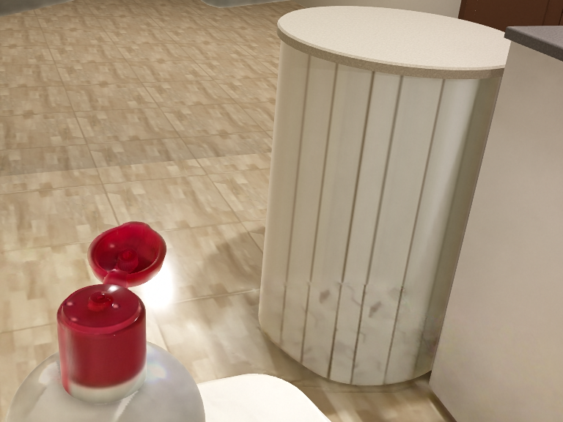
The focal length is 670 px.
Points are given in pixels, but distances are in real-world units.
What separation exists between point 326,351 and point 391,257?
1.149 ft

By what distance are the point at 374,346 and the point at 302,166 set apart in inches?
20.59

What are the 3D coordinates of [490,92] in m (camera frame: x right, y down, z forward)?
(0.479, -0.271, 1.542)

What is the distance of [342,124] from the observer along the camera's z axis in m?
1.562

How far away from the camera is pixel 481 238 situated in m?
1.600

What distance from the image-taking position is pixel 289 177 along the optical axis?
1747 mm

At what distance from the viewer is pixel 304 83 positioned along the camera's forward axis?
1614 mm

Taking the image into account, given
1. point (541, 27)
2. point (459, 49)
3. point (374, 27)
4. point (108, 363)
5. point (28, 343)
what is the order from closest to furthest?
point (108, 363) < point (541, 27) < point (459, 49) < point (374, 27) < point (28, 343)

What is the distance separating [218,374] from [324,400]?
0.982 ft

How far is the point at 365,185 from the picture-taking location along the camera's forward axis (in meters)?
1.592

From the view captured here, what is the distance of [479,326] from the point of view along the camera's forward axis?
163.8cm

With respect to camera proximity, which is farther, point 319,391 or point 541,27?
point 319,391

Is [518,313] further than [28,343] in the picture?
No

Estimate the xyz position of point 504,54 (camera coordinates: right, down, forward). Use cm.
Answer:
(52.6, -36.9, 158.7)

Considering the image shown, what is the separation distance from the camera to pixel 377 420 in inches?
68.84

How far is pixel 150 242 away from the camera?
0.233 meters

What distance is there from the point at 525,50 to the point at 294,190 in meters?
0.649

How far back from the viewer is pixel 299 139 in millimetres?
1678

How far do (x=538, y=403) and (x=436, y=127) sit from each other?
0.645 meters

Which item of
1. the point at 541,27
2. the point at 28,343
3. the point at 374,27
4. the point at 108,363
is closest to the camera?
the point at 108,363

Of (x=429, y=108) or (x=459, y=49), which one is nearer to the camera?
(x=429, y=108)

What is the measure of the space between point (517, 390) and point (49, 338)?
126.7 cm

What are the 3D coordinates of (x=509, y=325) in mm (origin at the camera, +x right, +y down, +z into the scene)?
(520, 261, 1532)
